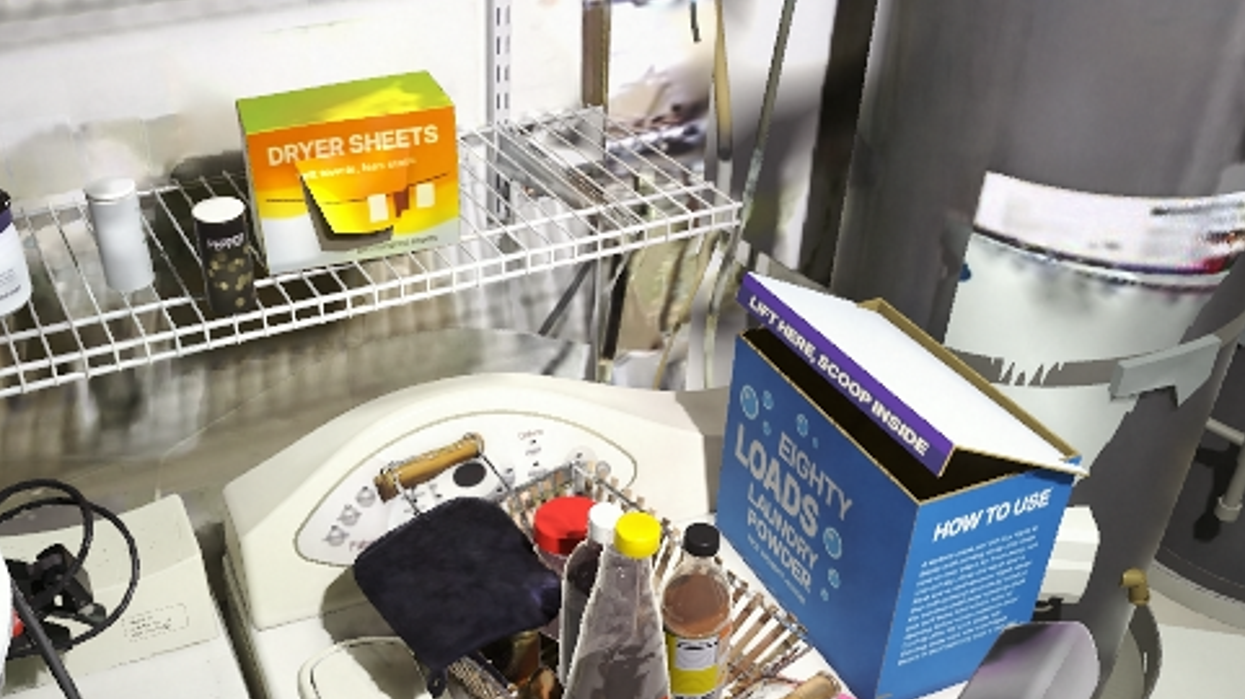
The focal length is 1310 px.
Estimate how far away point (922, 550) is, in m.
1.061
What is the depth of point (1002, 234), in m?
1.367
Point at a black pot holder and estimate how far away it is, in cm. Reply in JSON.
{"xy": [451, 591], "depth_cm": 113.3}
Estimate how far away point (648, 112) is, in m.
1.573
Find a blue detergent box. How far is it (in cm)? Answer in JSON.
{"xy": [858, 480], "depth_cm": 110.0}
